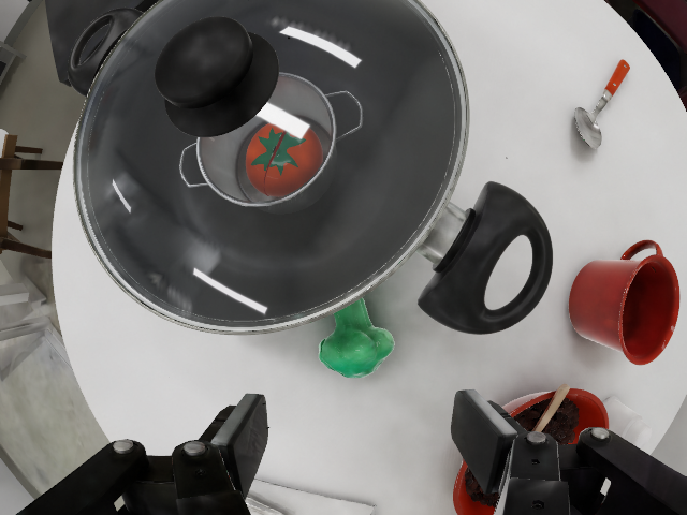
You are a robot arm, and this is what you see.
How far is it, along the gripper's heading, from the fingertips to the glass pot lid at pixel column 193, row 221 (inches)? About 0.9in.
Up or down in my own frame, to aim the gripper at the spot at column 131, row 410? Down.
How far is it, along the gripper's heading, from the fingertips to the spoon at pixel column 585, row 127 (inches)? About 5.2in.
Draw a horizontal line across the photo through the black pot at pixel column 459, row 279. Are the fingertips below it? Yes.
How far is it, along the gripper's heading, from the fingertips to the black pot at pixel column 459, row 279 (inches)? About 1.5in.
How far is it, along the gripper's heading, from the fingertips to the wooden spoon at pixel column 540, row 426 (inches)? About 3.7in.
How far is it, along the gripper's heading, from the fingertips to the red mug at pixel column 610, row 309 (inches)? About 2.9in.
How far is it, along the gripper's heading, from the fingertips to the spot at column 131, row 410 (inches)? About 6.2in.
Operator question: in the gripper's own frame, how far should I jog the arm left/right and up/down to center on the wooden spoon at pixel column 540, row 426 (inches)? Right: 6.4in, then down: 3.5in.
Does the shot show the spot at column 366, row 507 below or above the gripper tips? Below.
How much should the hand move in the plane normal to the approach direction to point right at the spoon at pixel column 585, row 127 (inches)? Right: 9.5in, then up: 7.4in.
